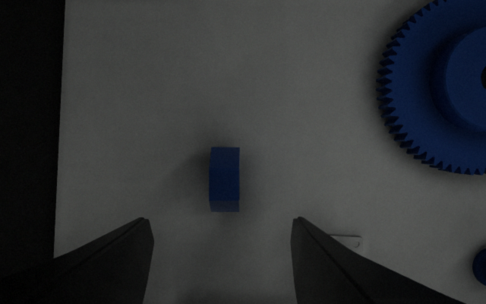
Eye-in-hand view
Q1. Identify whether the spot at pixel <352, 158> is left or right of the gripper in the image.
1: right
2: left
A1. 1

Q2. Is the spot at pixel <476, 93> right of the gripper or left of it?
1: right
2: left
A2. 1

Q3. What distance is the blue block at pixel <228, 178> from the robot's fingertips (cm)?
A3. 1.5 cm

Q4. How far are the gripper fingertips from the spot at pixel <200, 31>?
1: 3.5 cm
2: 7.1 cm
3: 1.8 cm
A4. 2

